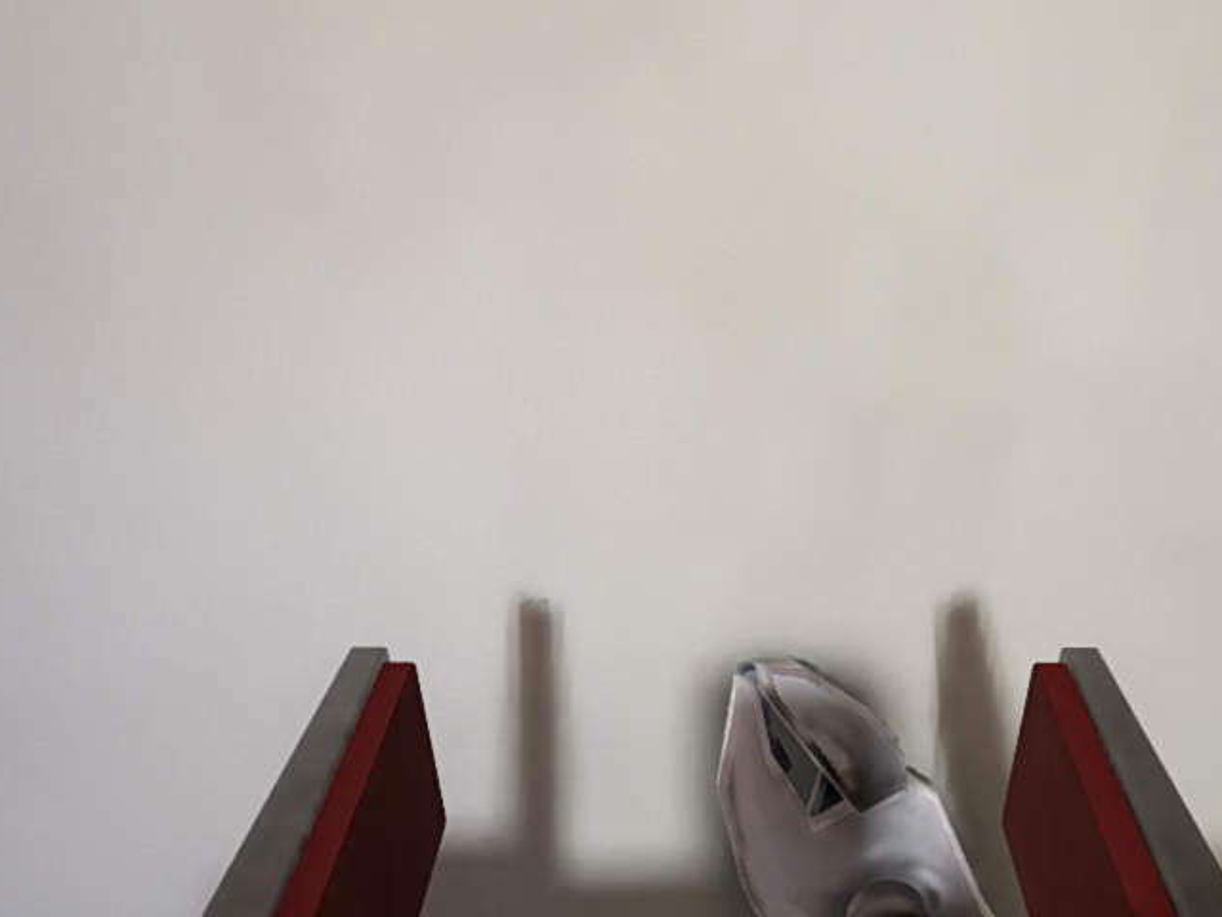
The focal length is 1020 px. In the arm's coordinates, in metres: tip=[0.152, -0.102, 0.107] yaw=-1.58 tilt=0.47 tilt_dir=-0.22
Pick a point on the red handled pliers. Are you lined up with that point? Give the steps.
Red handled pliers: at (804, 860)
Going straight down, the gripper lands at: (680, 606)
Gap right in the picture ~ 0.019 m
Gap up in the picture ~ -0.040 m
Picture right, in the arm's axes = (cos(yaw), sin(yaw)) = (cos(-1.58), sin(-1.58)) = (-0.009, -1.000)
Picture up, in the arm's axes = (-sin(yaw), cos(yaw)) = (1.000, -0.009)
Move = gap right * picture right + gap up * picture up = 0.019 * (-0.009, -1.000) + (-0.040) * (1.000, -0.009) = (-0.040, -0.019) m
Goal = tip + move = (0.152, -0.102) + (-0.040, -0.019) = (0.112, -0.121) m
Length of the move = sqrt((-0.040)**2 + (-0.019)**2) = 0.044 m
Lined up (within 0.02 m)? 0.044 >= 0.02, so no
